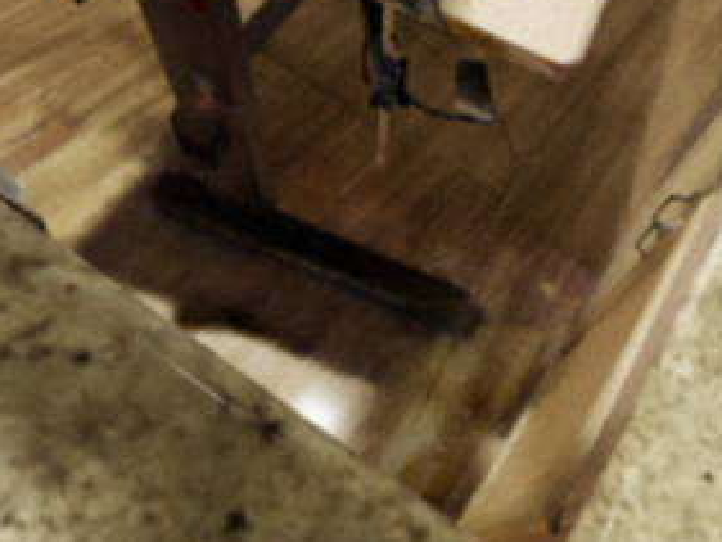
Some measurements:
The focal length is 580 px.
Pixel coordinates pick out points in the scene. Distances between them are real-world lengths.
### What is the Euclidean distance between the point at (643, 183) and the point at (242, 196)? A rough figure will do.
99 centimeters

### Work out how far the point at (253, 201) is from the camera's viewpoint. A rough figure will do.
120 centimeters

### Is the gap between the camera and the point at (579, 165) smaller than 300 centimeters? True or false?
true

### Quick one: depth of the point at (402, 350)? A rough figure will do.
124 centimeters

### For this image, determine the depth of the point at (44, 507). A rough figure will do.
26 centimeters

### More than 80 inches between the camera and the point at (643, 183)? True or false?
false

